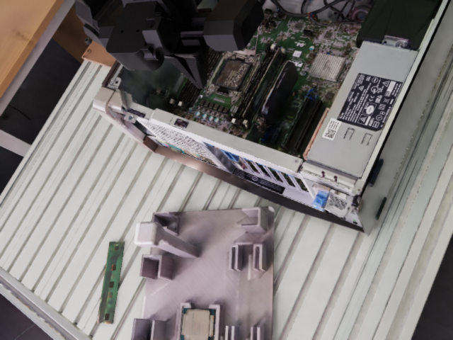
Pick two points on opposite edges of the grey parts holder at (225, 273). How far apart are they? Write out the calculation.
Physical span ~ 20.4 cm
Opposite edges: (140, 273), (273, 273)
Span in pixels = 273 - 140 = 133 px
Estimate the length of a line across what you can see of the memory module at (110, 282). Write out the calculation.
Physical span ~ 13.3 cm
Opposite edges: (104, 323), (117, 241)
Span in pixels = sqrt((117 - 104)**2 + (323 - 241)**2) = 83 px
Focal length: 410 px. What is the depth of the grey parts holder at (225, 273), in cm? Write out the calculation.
Distance from the camera = focal length * physical span / span in pixels = 410 * 20.4 / 133 = 62.9 cm
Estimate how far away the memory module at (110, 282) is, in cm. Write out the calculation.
Distance from the camera = focal length * physical span / span in pixels = 410 * 13.3 / 83 = 65.7 cm
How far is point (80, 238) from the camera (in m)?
0.75
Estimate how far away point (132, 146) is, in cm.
78.2
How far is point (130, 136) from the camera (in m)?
0.69
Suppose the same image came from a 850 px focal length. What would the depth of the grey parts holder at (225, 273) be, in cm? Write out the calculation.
Distance from the camera = focal length * physical span / span in pixels = 850 * 20.4 / 133 = 130.4 cm
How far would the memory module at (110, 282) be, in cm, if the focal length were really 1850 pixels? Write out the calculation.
Distance from the camera = focal length * physical span / span in pixels = 1850 * 13.3 / 83 = 296.4 cm
